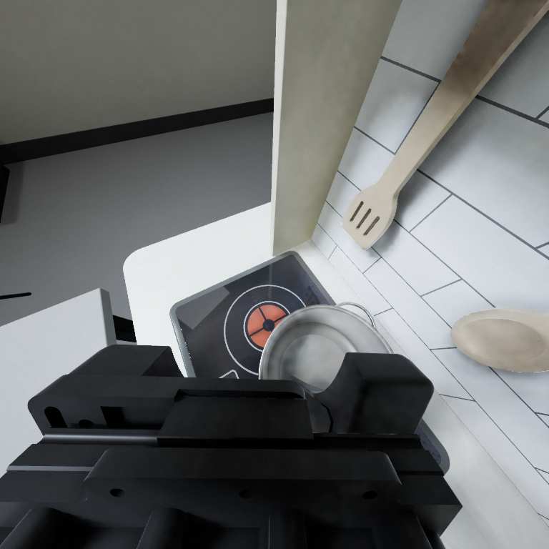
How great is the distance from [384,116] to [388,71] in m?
0.023

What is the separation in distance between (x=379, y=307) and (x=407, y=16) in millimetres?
223

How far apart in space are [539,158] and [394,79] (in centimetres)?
9.2

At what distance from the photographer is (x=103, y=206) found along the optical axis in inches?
40.55

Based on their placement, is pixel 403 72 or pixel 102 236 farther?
pixel 102 236

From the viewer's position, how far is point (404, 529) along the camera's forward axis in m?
0.027

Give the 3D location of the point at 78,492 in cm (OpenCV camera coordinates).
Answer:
(-3.2, 3.6, 2.8)

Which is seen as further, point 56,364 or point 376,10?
point 56,364

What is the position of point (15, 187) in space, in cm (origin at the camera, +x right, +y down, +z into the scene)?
(-165.6, -55.5, 107.4)

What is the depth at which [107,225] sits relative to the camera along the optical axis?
966mm

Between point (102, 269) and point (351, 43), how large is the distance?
1173 millimetres

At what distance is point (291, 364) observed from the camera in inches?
7.30

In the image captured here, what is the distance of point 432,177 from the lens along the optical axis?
11.3 centimetres

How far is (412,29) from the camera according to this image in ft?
0.312

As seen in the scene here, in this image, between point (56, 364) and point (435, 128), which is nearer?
point (435, 128)

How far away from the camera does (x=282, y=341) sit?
0.638 feet

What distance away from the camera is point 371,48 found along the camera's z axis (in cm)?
10.5
